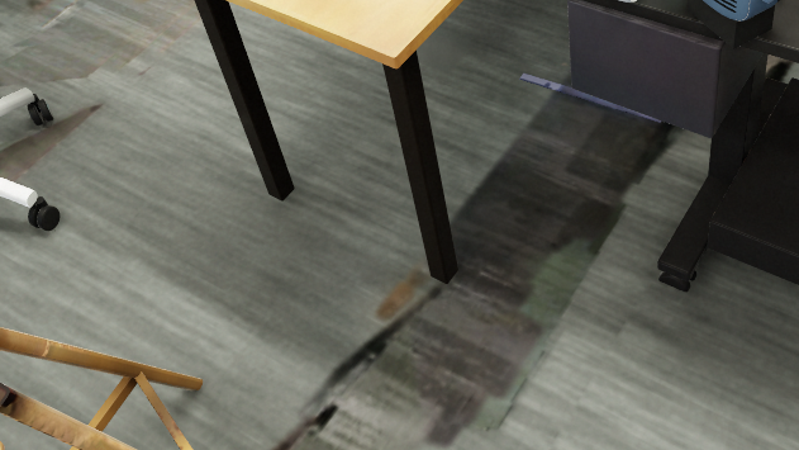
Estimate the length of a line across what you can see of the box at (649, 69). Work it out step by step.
True span ≈ 29.1 cm
Edge pixels: (569, 46), (737, 95)
Span in the image = √((737 − 569)² + (95 − 46)²) = 175 px
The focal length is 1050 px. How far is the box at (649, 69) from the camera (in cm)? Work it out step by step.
Distance from the camera = focal length × true span ÷ span in the image = 1050 × 29.1 ÷ 175 = 174.6 cm
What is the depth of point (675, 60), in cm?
164.9
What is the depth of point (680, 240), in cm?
211.5
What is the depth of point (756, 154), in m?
2.126
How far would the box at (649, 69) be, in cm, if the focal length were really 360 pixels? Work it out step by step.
Distance from the camera = focal length × true span ÷ span in the image = 360 × 29.1 ÷ 175 = 59.9 cm
